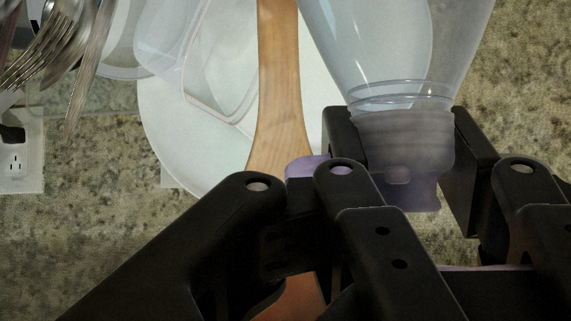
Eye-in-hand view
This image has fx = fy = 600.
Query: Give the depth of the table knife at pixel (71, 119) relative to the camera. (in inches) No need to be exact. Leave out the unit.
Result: 14
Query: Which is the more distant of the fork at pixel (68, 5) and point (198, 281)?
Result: fork at pixel (68, 5)
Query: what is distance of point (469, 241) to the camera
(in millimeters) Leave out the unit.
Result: 656
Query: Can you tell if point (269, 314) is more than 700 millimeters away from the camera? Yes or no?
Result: No
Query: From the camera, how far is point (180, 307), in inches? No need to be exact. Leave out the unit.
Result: 4
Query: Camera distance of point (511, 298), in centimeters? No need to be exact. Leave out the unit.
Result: 9
